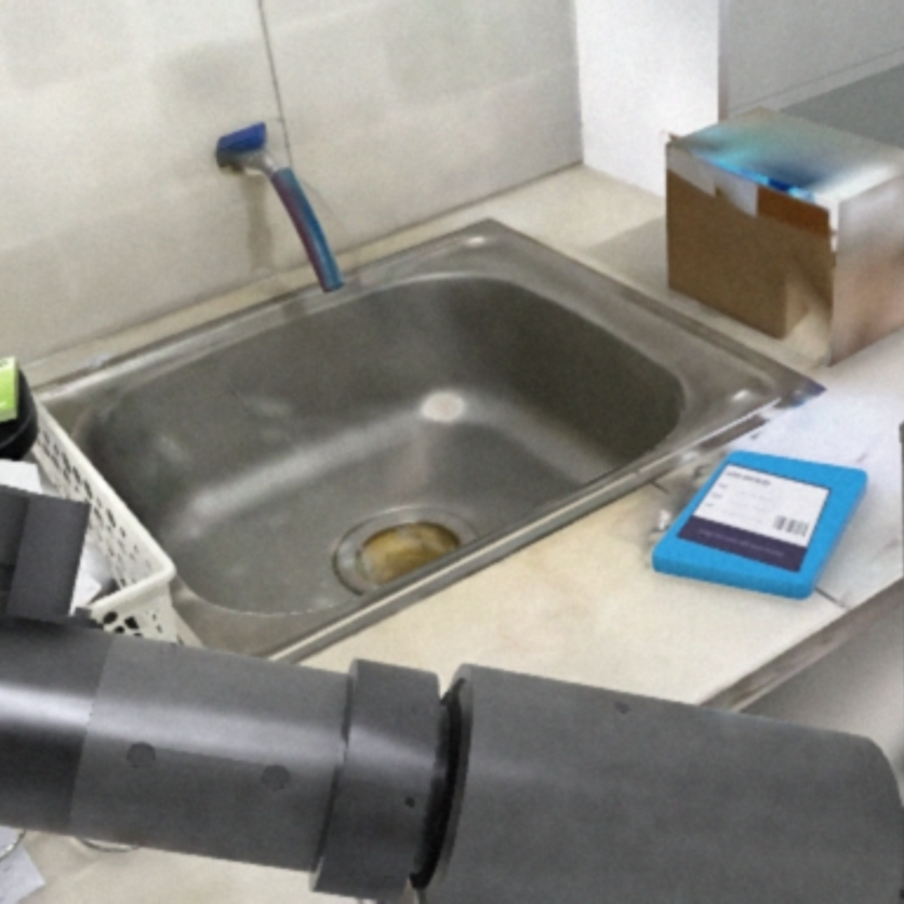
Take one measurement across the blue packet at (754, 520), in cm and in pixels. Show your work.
Physical size ≈ 9.2 cm
Endpoints: (687, 507), (842, 537)
Apparent size = √((842 - 687)² + (537 - 507)²) = 158 px
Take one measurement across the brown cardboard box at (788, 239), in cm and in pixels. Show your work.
Physical size ≈ 16.1 cm
Endpoints: (759, 336), (823, 125)
Apparent size = √((823 - 759)² + (336 - 125)²) = 220 px
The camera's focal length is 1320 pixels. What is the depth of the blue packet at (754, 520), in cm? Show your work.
Distance = focal length · physical size / apparent size = 1320 · 9.2 / 158 = 76.9 cm
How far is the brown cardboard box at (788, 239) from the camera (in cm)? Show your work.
Distance = focal length · physical size / apparent size = 1320 · 16.1 / 220 = 96.6 cm
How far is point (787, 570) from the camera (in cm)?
74.2
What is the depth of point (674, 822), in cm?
28.9
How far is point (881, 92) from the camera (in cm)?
142.2
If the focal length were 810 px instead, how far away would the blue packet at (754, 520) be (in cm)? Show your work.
Distance = focal length · physical size / apparent size = 810 · 9.2 / 158 = 47.2 cm
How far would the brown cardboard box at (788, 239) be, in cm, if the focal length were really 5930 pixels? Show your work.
Distance = focal length · physical size / apparent size = 5930 · 16.1 / 220 = 434.0 cm
